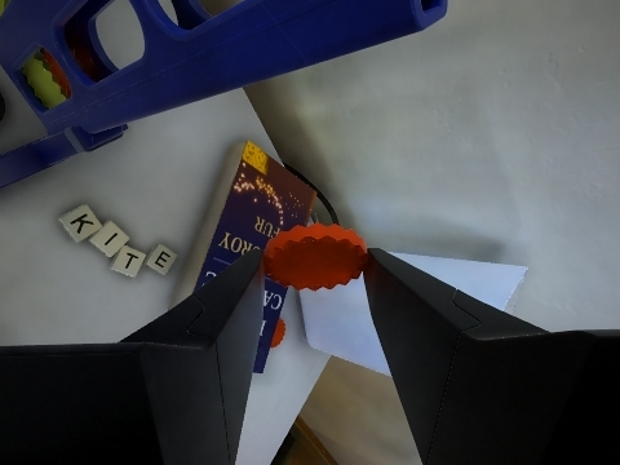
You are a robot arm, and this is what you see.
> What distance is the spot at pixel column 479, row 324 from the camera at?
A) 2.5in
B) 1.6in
A) 2.5in
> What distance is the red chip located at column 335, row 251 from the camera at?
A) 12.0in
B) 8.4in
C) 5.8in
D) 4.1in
D) 4.1in
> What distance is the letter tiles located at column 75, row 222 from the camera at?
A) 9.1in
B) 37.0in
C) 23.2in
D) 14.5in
A) 9.1in
